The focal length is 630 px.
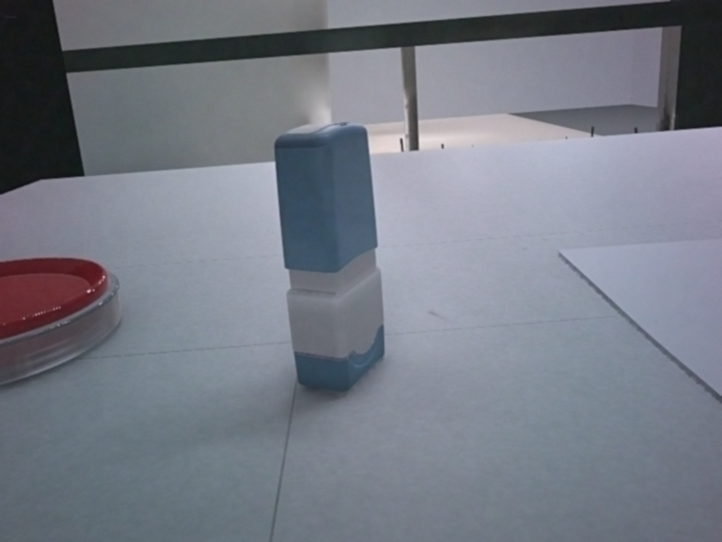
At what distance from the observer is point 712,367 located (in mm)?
146

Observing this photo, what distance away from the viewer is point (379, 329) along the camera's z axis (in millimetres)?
163

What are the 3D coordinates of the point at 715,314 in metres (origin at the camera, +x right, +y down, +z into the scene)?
(0.097, 0.012, 0.174)

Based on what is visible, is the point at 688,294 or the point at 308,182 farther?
the point at 688,294

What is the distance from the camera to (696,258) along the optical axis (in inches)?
8.68

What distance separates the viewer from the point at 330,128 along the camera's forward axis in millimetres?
137

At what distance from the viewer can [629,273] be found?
0.211 m

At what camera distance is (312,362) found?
15.0 centimetres

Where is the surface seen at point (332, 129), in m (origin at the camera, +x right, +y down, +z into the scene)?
(-0.006, -0.030, 0.136)

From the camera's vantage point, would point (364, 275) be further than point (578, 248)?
No

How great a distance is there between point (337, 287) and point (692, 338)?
92 millimetres

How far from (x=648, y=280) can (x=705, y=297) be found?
2.0cm

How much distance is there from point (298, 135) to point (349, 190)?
1.7cm

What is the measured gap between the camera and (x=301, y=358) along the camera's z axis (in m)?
0.151

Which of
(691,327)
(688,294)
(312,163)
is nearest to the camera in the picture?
(312,163)

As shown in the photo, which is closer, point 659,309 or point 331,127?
point 331,127

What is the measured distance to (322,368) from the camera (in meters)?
0.149

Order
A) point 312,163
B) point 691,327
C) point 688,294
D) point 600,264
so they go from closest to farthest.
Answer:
point 312,163 → point 691,327 → point 688,294 → point 600,264

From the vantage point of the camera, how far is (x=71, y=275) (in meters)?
0.219

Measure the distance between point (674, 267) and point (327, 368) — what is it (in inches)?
5.20

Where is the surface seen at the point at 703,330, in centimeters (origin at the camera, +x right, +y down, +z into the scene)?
(8.9, 1.6, 16.5)

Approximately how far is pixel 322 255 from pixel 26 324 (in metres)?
0.087
